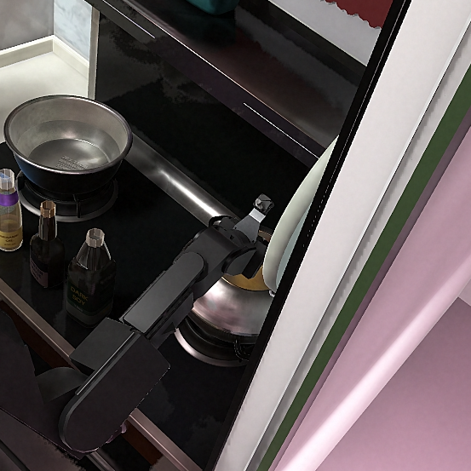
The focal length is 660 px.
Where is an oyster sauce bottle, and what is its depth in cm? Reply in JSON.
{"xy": [50, 249], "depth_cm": 126.0}
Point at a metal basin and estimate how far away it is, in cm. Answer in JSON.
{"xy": [82, 158], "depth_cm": 145.2}
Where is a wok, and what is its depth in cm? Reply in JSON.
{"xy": [204, 327], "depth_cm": 121.5}
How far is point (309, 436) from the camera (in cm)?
114.7
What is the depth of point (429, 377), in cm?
245.6
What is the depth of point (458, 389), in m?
2.458
